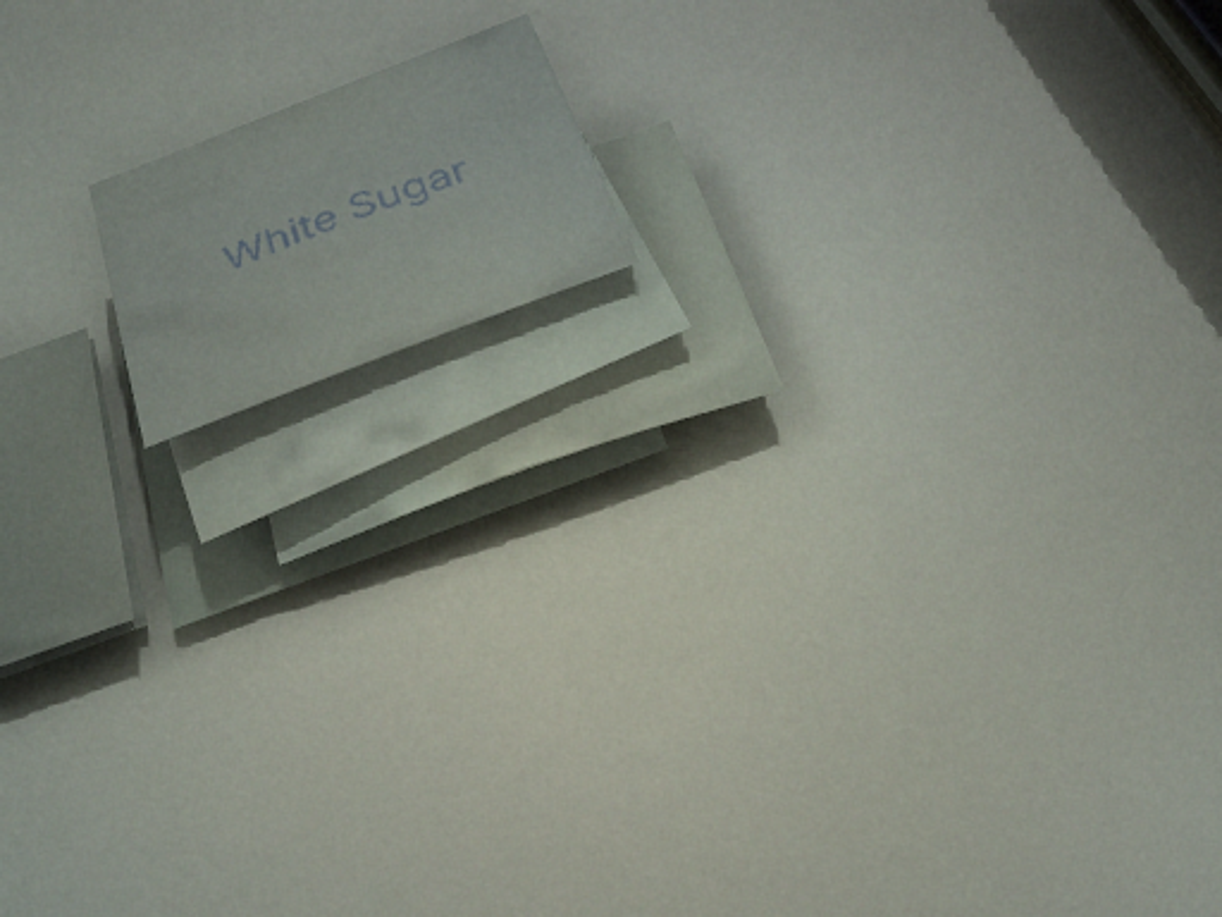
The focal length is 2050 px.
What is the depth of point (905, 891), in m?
0.213
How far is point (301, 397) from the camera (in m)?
0.252
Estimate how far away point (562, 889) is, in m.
0.221
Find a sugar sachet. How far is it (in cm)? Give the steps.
Pixel: (495, 218)
Endpoints: (116, 312), (582, 138)
Size in pixels = √((582 − 116)² + (312 − 138)²) = 497 px
True size ≈ 6.3 cm
Distance from the camera = focal length × true size ÷ size in pixels = 2050 × 6.3 ÷ 497 = 26.0 cm
